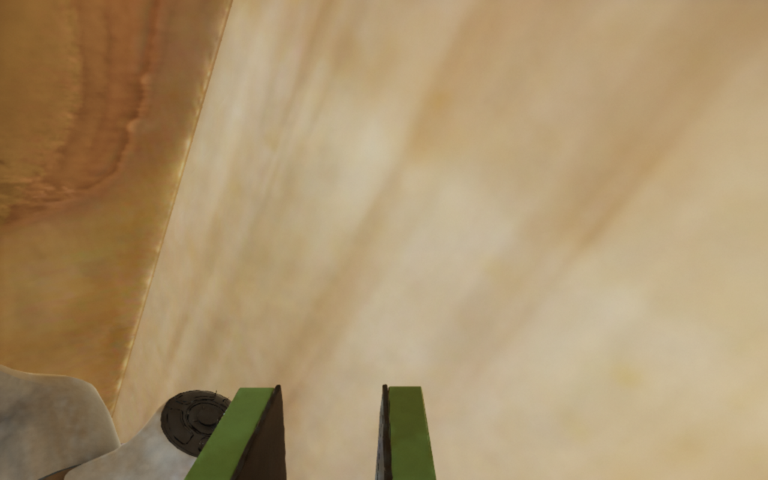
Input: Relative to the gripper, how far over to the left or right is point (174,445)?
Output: left: 13.9 centimetres
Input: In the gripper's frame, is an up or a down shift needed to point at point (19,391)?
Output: down
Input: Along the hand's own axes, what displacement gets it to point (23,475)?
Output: left: 23.2 centimetres, down: 14.7 centimetres, forward: 18.4 centimetres
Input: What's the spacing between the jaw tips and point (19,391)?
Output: about 35.3 centimetres
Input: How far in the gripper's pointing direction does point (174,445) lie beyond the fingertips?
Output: about 20.4 centimetres
